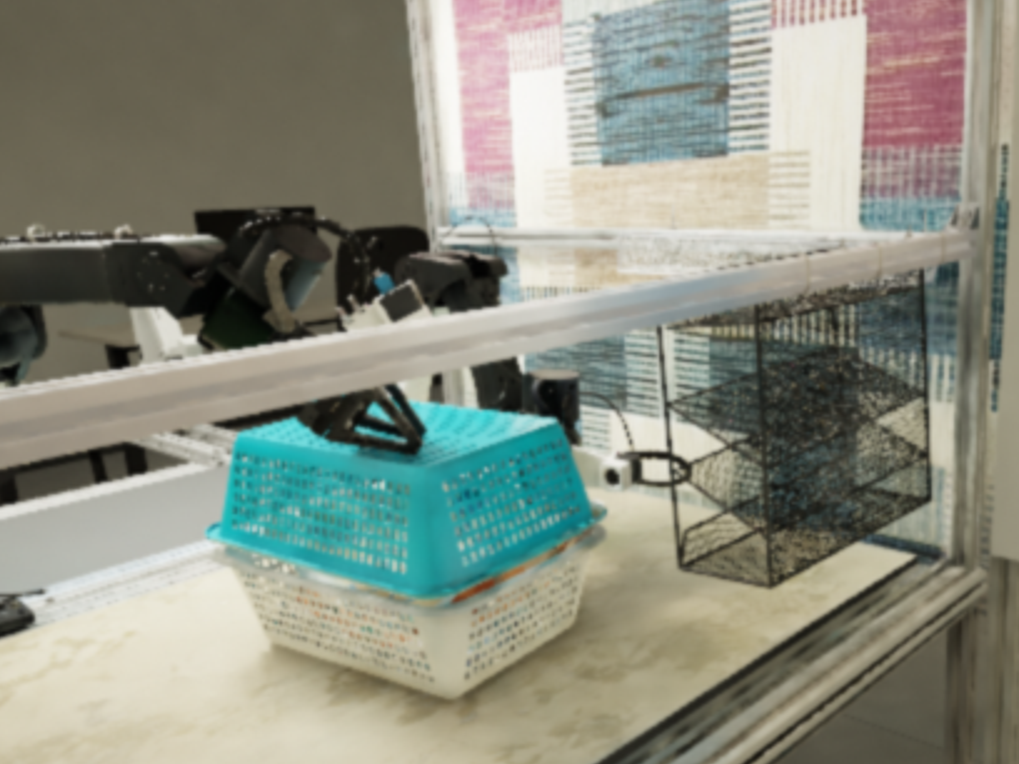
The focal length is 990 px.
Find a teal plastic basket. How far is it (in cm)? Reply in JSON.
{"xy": [443, 458], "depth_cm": 87.8}
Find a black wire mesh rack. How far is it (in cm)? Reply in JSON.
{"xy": [820, 550], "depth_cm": 98.5}
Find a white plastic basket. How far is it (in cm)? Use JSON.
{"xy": [453, 645], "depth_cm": 88.0}
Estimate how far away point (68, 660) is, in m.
1.029
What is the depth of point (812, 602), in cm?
108.9
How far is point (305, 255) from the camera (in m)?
0.817
